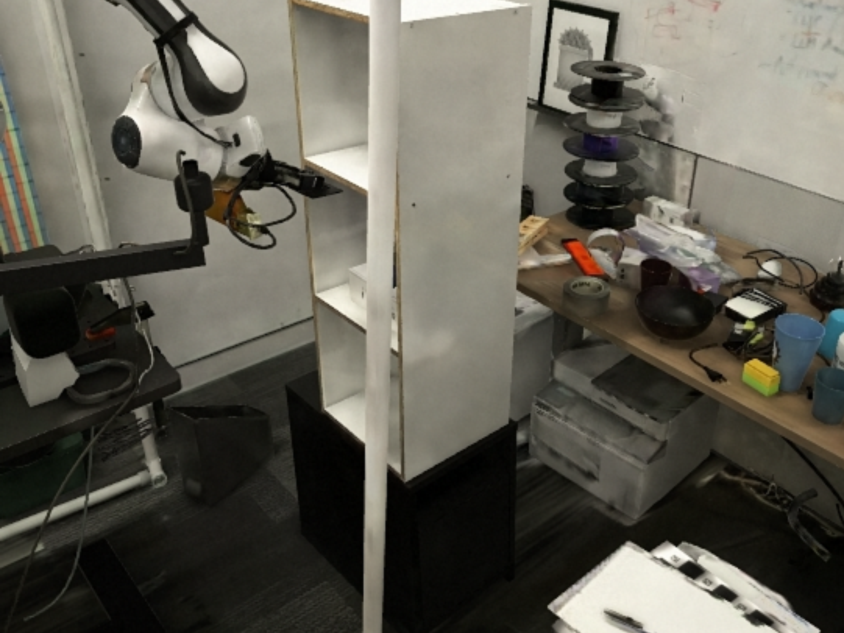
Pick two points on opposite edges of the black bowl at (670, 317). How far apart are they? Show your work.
Physical size ≈ 17.8 cm
Edge pixels: (636, 313), (716, 313)
Size in the image = 716 − 636 = 80 px
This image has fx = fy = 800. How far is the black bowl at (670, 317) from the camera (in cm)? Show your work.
Distance = focal length × physical size / size in the image = 800 × 17.8 / 80 = 178.0 cm
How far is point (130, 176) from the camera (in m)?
2.403
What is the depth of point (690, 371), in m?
1.617
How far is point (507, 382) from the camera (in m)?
1.748
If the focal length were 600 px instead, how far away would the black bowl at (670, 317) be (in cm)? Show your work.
Distance = focal length × physical size / size in the image = 600 × 17.8 / 80 = 133.5 cm
